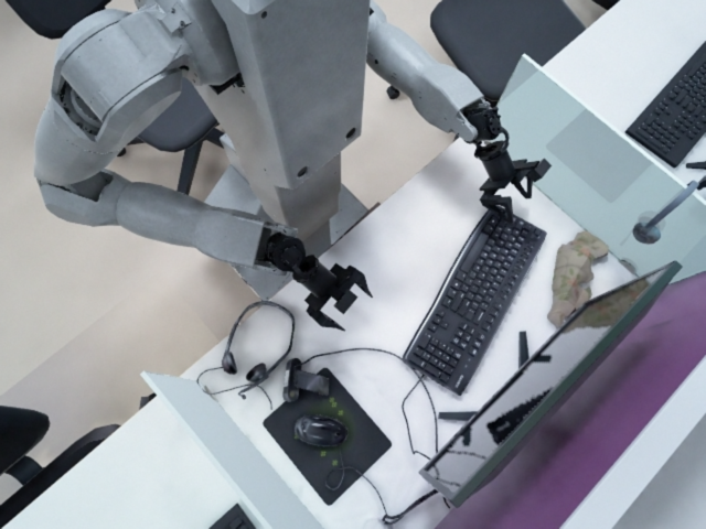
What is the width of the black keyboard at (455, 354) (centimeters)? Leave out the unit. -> 15.6
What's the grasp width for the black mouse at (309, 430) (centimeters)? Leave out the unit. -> 6.3
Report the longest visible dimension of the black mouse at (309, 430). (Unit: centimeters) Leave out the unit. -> 11.0
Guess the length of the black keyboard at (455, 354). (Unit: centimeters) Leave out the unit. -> 44.6
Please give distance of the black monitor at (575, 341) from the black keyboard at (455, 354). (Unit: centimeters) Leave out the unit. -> 28.2
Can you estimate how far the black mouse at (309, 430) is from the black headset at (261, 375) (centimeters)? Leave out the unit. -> 15.2
